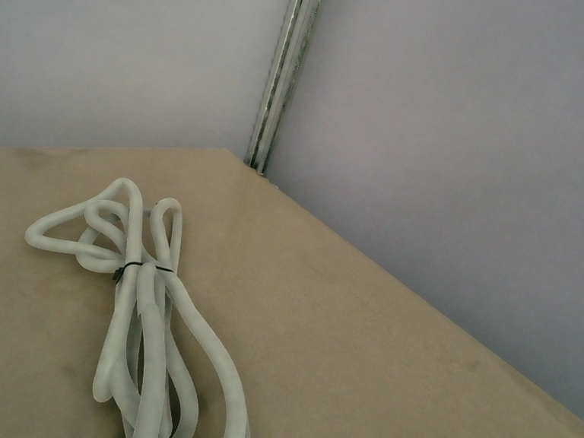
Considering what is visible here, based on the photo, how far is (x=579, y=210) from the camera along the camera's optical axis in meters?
0.248

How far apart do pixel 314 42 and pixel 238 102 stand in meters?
0.128

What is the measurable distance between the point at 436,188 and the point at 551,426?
0.707 feet

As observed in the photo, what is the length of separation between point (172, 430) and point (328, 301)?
0.128 metres

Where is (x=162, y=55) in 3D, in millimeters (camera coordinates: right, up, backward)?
(-134, 169, -290)

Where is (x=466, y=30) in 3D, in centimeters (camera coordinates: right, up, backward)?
(16.9, 18.3, -27.1)

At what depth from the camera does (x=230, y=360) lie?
111 mm

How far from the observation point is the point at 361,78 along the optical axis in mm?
342

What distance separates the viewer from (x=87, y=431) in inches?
4.35

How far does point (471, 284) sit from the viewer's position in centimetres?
31.3

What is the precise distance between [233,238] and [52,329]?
131 millimetres

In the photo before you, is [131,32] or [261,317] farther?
[131,32]

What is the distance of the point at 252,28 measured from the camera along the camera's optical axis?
34.2 cm

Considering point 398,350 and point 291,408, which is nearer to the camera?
point 291,408

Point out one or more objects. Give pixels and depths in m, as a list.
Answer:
- white power strip cord [162,251]: 0.155 m

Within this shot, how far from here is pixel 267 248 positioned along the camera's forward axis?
24.7cm

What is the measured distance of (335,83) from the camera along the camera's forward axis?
0.364 meters

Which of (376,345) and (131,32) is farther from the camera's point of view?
(131,32)
